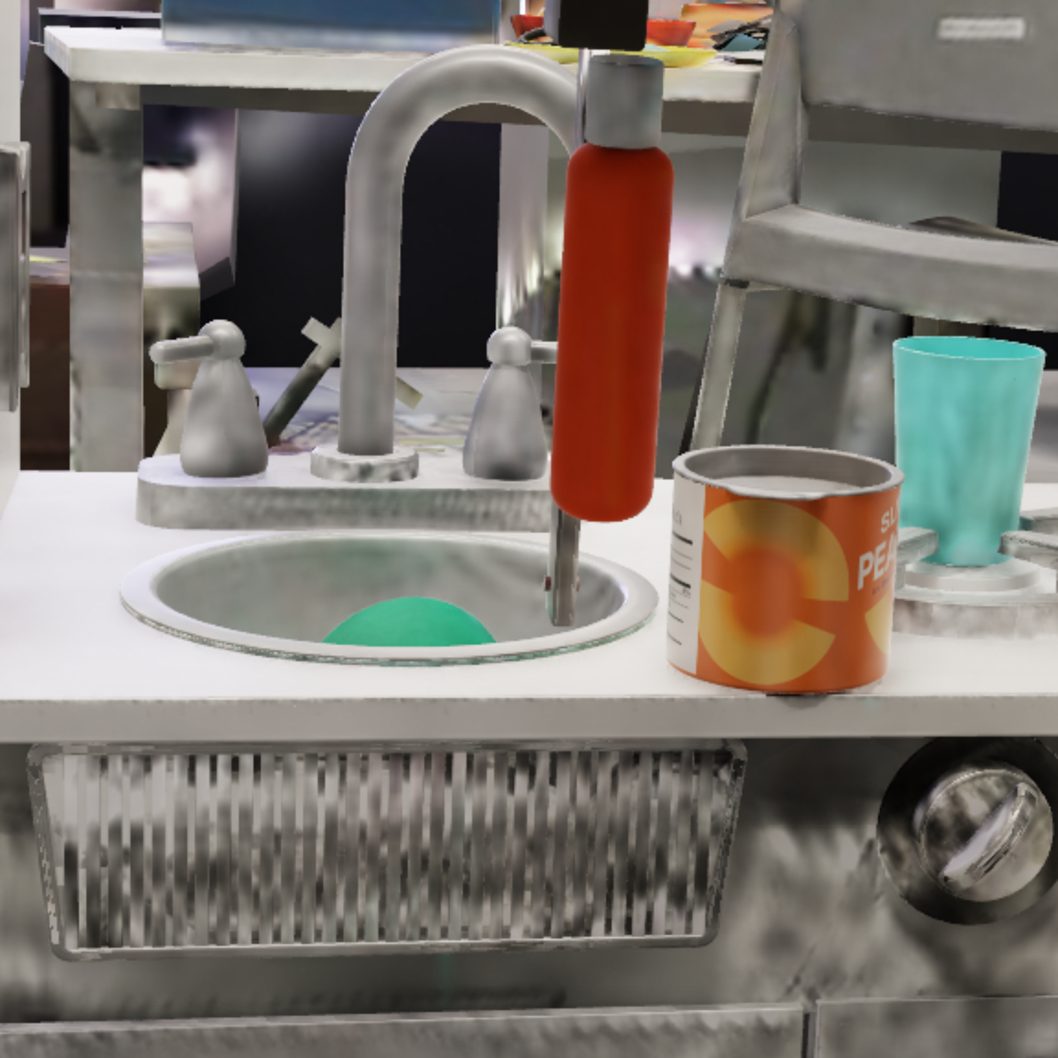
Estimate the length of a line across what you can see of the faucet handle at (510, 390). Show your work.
True size ≈ 5.5 cm
Edges: (503, 481), (516, 327)
Apparent size = √((516 − 503)² + (481 − 327)²) = 155 px
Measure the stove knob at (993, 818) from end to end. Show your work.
True size ≈ 4.0 cm
Edges: (933, 879), (1032, 780)
Apparent size = √((1032 − 933)² + (879 − 780)²) = 140 px
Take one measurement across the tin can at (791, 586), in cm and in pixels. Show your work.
True size ≈ 6.3 cm
Edges: (668, 579), (894, 592)
Apparent size = √((894 − 668)² + (592 − 579)²) = 226 px
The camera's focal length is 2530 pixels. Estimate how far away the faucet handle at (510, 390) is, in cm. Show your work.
Distance = focal length × true size ÷ apparent size = 2530 × 5.5 ÷ 155 = 89.8 cm
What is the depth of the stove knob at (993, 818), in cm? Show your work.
Distance = focal length × true size ÷ apparent size = 2530 × 4.0 ÷ 140 = 72.3 cm
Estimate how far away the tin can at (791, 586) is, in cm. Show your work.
Distance = focal length × true size ÷ apparent size = 2530 × 6.3 ÷ 226 = 70.5 cm
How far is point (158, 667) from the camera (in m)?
0.69
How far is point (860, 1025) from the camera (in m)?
0.73
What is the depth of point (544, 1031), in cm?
71.0
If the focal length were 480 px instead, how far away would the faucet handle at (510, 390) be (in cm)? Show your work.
Distance = focal length × true size ÷ apparent size = 480 × 5.5 ÷ 155 = 17.0 cm
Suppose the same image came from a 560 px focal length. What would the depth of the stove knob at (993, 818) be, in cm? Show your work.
Distance = focal length × true size ÷ apparent size = 560 × 4.0 ÷ 140 = 16.0 cm
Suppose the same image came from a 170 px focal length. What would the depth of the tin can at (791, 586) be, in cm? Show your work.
Distance = focal length × true size ÷ apparent size = 170 × 6.3 ÷ 226 = 4.7 cm
